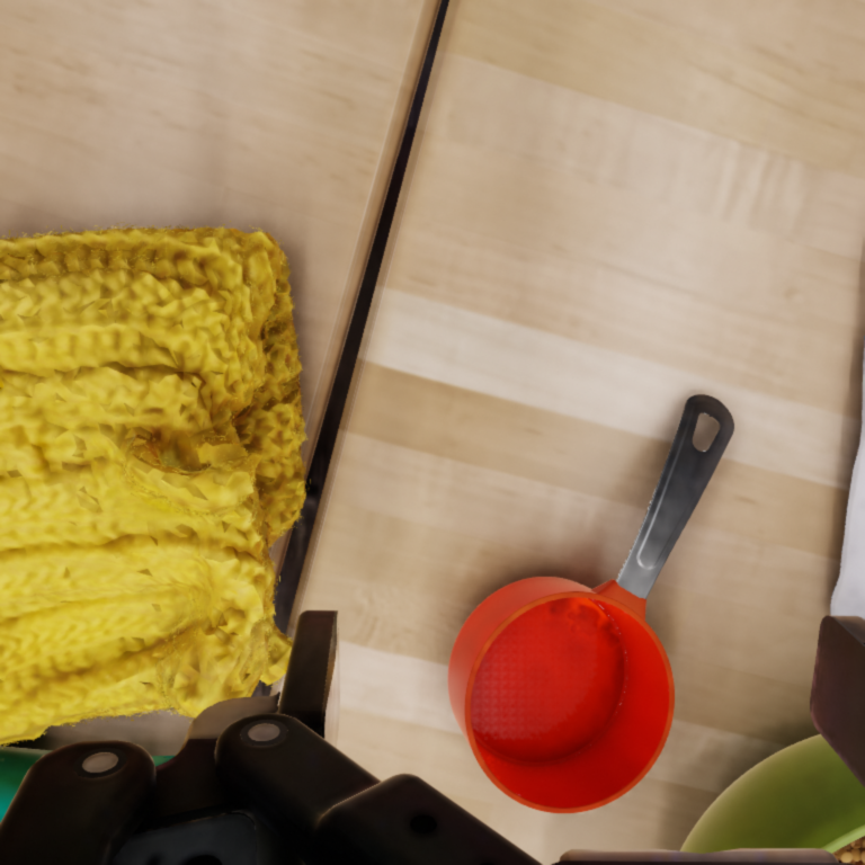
- How much does the wrist need to advance for the fingertips to be even with the large red measuring cup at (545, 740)? No need to be exact.
- around 0.13 meters
- Tell me which is closer to the gripper: pixel (16, 759) or pixel (448, 50).
- pixel (448, 50)
- Quick one: lateral offset from the jaws to pixel (574, 814)? No need to be exact.
- right by 0.04 meters
- Looking down the gripper's axis, how far ahead of the tips is pixel (574, 814)? No need to be exact.
- around 0.14 meters
